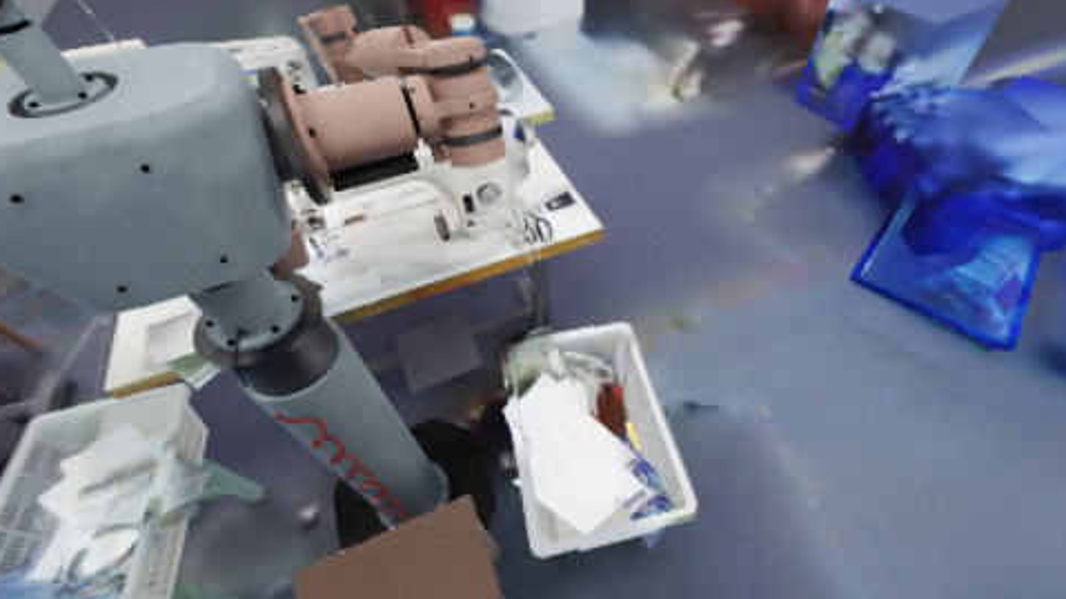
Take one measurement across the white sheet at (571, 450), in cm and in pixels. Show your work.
Physical size ≈ 35.1 cm
Opposite edges: (532, 379), (607, 516)
Apparent size = √((607 − 532)² + (516 − 379)²) = 156 px
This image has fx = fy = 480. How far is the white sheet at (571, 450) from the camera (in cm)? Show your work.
Distance from the camera = focal length × physical size / apparent size = 480 × 35.1 / 156 = 108.0 cm
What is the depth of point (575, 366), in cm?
123.0
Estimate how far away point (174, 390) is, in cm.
115.4
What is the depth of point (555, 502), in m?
1.010
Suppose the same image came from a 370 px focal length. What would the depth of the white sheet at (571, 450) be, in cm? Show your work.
Distance from the camera = focal length × physical size / apparent size = 370 × 35.1 / 156 = 83.2 cm
